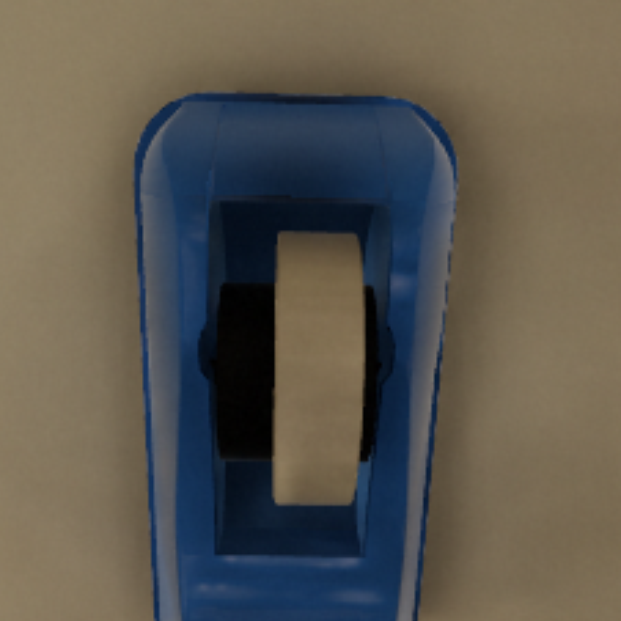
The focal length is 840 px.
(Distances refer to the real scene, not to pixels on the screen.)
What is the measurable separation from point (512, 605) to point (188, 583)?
7.9 centimetres

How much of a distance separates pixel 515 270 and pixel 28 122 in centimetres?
9.1

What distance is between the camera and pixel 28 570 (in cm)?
17.1

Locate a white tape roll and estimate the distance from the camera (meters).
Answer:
[325,454], 0.111 meters

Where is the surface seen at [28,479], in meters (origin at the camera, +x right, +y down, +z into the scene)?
(-0.057, 0.034, 0.166)

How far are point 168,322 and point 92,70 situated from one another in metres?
0.053

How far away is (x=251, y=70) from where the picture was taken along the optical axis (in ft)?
0.497

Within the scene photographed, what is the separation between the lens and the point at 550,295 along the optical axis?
0.530ft

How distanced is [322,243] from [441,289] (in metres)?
0.021

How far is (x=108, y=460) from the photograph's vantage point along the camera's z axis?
6.54 inches

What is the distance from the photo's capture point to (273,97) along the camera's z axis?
14.4 centimetres

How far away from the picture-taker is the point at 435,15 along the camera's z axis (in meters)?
0.151

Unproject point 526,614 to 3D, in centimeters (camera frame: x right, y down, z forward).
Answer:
(4.7, 6.6, 17.7)

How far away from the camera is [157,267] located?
0.405 feet

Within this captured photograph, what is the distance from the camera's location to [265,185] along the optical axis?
0.121 m
